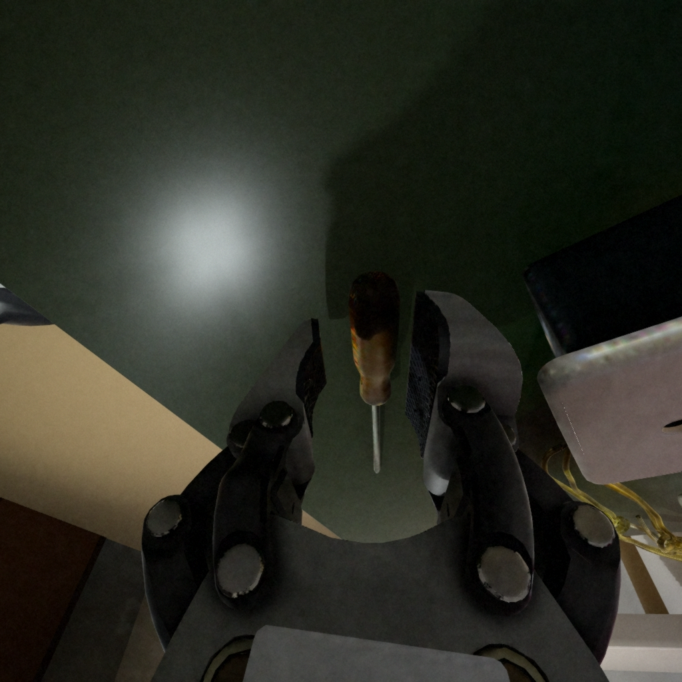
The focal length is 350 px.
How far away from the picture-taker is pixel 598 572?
0.065m

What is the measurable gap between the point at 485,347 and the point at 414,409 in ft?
0.166

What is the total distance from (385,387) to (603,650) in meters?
0.100

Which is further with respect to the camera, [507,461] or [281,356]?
[281,356]

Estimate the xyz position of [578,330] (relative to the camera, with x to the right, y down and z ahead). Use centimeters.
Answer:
(6.4, -0.3, 9.4)

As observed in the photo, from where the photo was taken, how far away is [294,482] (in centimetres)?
10.4

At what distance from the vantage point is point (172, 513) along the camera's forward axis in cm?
7.7

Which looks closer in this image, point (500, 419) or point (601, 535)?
point (601, 535)

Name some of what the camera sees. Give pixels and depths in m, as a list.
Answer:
- brown handled screwdriver (371, 358): 0.130 m

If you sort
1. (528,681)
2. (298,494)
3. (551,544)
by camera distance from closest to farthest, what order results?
1. (528,681)
2. (551,544)
3. (298,494)

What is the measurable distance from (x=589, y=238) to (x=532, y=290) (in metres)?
0.023

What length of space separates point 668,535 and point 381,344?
11.31 inches

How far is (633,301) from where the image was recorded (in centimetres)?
9.0

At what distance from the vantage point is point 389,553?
0.208 feet

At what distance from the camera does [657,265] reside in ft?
0.302

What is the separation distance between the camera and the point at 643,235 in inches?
3.92

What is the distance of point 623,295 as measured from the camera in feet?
0.304

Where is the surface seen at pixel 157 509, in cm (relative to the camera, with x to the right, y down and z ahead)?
(-4.1, 3.7, 7.8)
